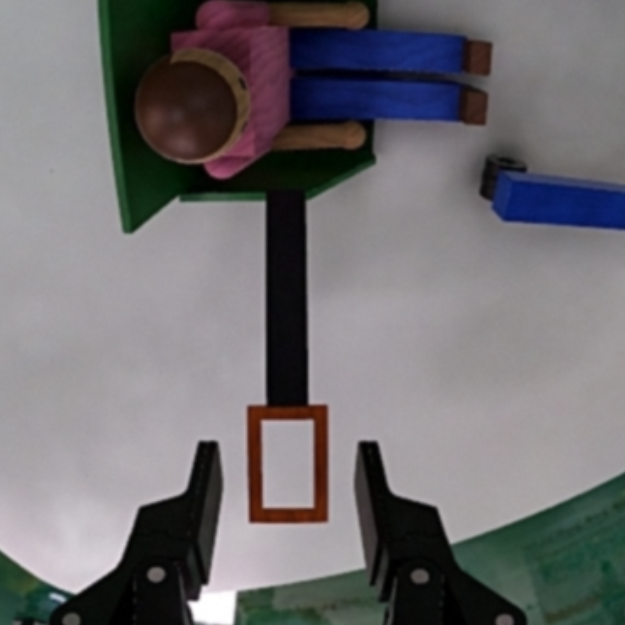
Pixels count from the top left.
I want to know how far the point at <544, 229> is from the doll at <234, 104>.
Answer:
I get 17.0 cm.
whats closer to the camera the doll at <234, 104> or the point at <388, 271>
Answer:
It's the doll at <234, 104>.
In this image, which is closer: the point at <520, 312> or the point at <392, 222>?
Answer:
Pretty sure it's the point at <392, 222>.
